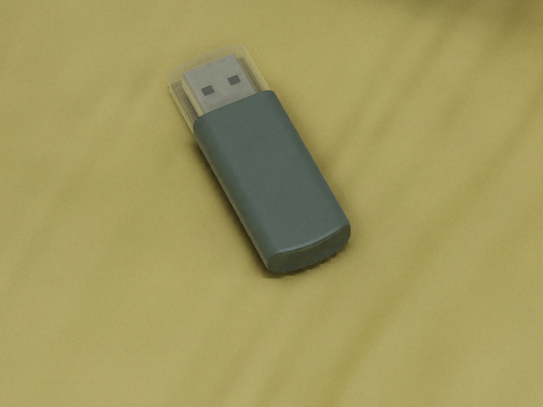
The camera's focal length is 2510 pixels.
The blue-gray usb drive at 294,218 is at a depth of fifty centimetres.
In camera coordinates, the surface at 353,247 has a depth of fifty-one centimetres.
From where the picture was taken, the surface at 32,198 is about fifty-two centimetres away.
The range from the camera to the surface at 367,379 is forty-nine centimetres.
